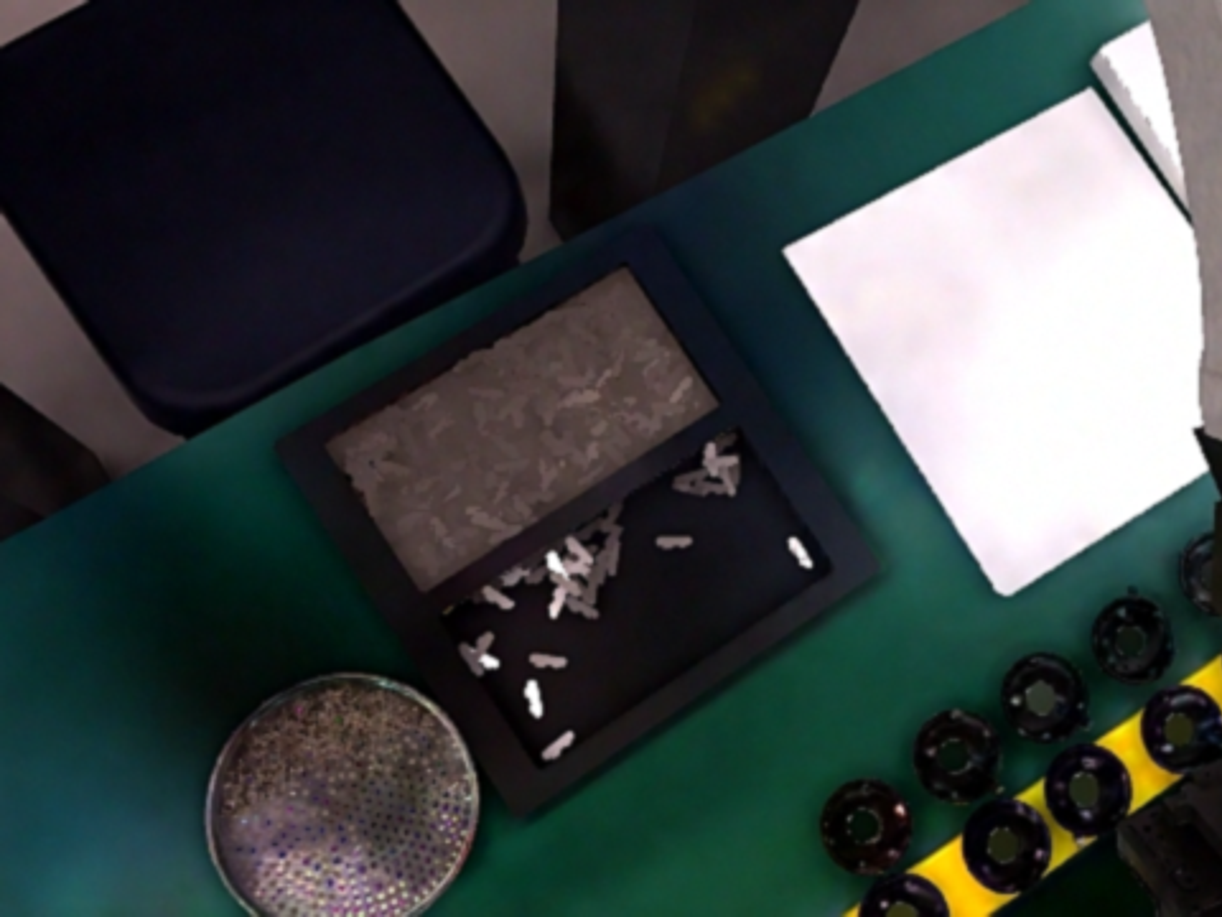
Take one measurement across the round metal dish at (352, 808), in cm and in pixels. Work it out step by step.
Actual size ≈ 11.3 cm
Edge pixels: (206, 794), (477, 794)
Apparent size = 477 - 206 = 271 px
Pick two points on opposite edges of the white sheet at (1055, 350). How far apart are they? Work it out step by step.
Actual size ≈ 20.2 cm
Edge pixels: (940, 165), (1152, 504)
Apparent size = √((1152 - 940)² + (504 - 165)²) = 400 px
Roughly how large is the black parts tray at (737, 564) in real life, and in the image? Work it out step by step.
Actual size ≈ 20.2 cm
Edge pixels: (394, 631), (760, 387)
Apparent size = √((760 - 394)² + (631 - 387)²) = 440 px
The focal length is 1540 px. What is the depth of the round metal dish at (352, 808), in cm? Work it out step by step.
Depth = focal length · actual size / apparent size = 1540 · 11.3 / 271 = 64.2 cm
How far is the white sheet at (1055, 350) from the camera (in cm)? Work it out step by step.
Depth = focal length · actual size / apparent size = 1540 · 20.2 / 400 = 77.8 cm
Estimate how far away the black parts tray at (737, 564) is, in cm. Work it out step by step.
Depth = focal length · actual size / apparent size = 1540 · 20.2 / 440 = 70.7 cm
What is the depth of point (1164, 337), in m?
0.793
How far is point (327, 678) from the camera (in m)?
0.674
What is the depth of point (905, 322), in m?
0.769
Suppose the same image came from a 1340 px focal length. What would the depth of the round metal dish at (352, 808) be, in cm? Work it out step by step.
Depth = focal length · actual size / apparent size = 1340 · 11.3 / 271 = 55.9 cm
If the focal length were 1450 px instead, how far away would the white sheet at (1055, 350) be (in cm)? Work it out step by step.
Depth = focal length · actual size / apparent size = 1450 · 20.2 / 400 = 73.2 cm
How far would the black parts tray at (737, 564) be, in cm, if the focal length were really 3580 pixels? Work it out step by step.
Depth = focal length · actual size / apparent size = 3580 · 20.2 / 440 = 164.4 cm
